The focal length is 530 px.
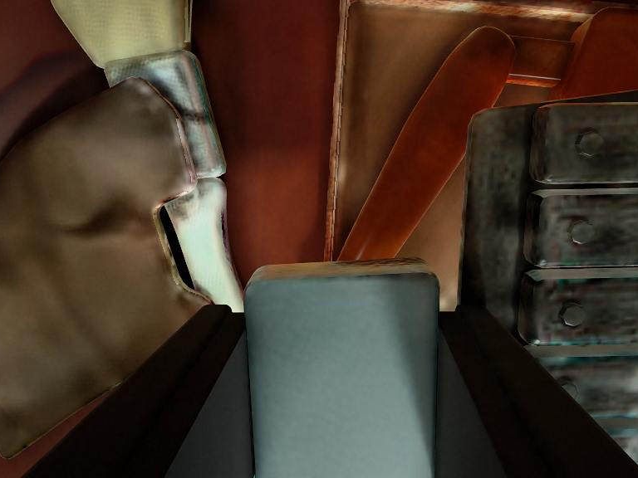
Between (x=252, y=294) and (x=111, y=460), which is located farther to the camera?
(x=252, y=294)

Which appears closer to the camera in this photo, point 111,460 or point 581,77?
point 111,460

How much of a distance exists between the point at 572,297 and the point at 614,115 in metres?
0.023

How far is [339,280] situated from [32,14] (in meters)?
0.138

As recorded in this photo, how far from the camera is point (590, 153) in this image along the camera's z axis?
0.198 feet

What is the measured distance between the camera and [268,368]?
0.068m

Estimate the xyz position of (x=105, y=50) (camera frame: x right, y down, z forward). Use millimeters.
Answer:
(-55, -49, 143)

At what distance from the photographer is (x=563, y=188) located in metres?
0.067

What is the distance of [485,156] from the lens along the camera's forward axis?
67 mm

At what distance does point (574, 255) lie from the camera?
0.064 metres

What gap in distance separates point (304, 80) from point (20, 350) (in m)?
0.111

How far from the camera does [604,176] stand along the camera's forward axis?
62mm

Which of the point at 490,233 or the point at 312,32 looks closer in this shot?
the point at 490,233

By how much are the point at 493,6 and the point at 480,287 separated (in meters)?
0.093

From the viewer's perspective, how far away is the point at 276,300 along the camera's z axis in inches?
2.60

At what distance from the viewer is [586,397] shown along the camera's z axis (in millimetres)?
68

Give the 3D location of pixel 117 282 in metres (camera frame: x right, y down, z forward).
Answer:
(-0.055, 0.012, 0.149)
